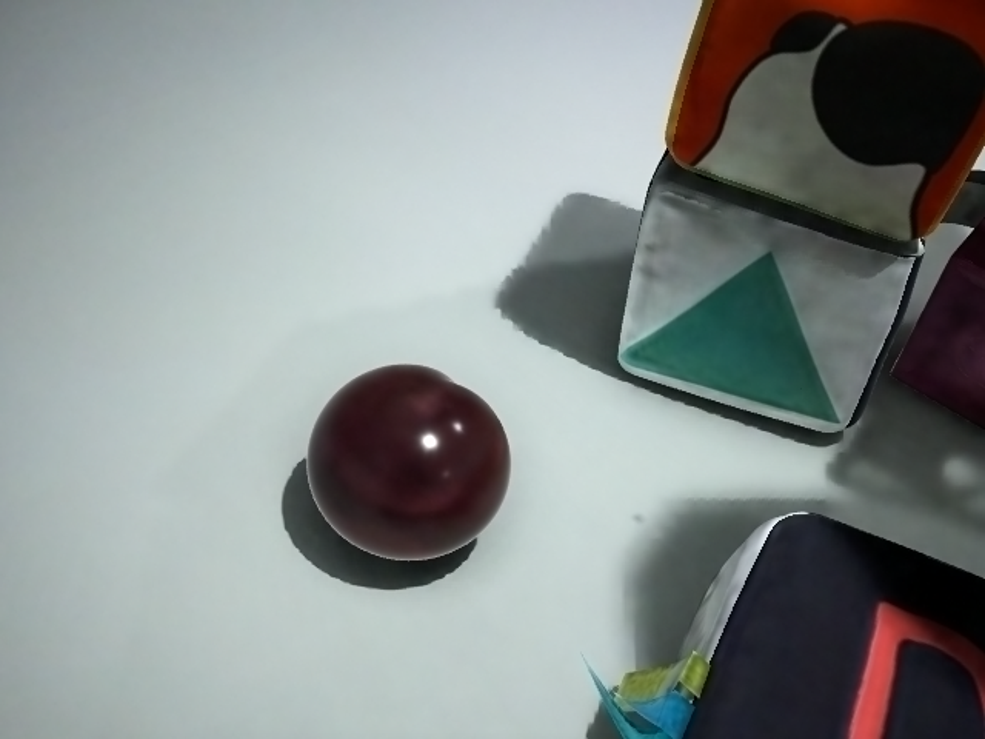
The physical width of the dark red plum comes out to 53 millimeters.
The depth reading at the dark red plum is 300 millimeters.
